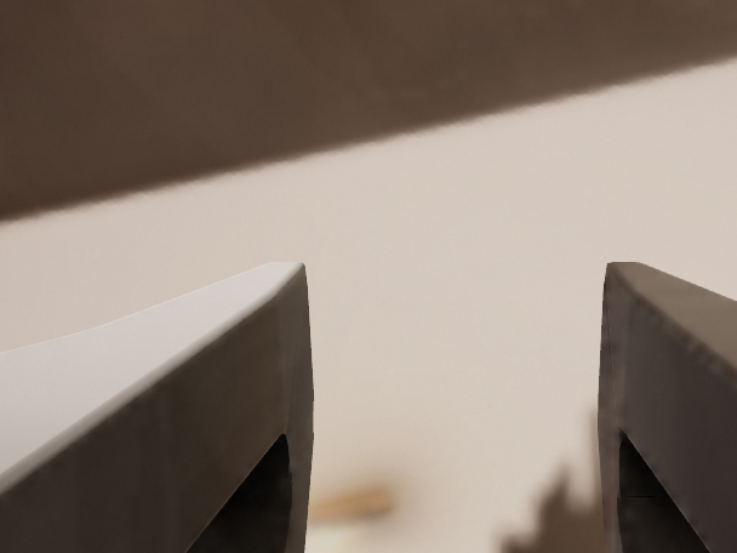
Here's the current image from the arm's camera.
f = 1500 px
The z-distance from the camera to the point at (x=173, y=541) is 6.9 cm.
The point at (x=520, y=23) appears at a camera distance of 119.9 cm.
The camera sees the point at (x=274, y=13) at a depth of 122.2 cm.
